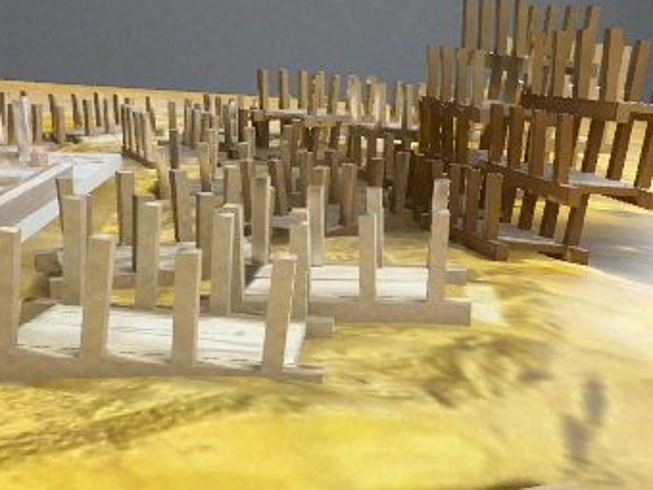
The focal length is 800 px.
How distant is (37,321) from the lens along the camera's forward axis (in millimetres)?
414

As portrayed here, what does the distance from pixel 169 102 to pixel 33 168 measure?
33.4 centimetres

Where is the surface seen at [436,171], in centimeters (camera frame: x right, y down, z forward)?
(10.2, -6.7, 73.7)

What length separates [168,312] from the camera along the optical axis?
1.450ft

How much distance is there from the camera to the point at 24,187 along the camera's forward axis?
26.62 inches

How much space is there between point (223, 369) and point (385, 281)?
6.36 inches

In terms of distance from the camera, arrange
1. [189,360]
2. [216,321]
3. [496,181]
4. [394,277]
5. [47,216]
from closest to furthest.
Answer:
[189,360] → [216,321] → [394,277] → [496,181] → [47,216]

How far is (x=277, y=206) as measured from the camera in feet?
2.404

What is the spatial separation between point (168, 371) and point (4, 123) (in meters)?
1.094

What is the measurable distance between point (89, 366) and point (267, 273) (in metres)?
0.171

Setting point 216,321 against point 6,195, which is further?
point 6,195

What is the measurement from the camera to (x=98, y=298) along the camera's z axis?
36.2 cm

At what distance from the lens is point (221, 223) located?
432mm

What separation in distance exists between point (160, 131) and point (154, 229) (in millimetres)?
960

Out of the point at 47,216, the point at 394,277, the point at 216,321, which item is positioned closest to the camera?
the point at 216,321

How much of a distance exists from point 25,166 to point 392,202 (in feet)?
1.262

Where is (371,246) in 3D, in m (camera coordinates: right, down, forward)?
(0.026, 0.001, 0.452)

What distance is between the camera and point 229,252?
1.427 ft

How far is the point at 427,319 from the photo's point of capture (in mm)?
462

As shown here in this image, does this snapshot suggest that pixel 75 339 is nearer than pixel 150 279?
Yes

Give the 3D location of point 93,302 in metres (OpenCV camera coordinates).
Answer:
(-0.102, 0.026, 0.362)

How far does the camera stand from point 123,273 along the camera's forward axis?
53.3cm

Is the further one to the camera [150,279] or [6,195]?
[6,195]
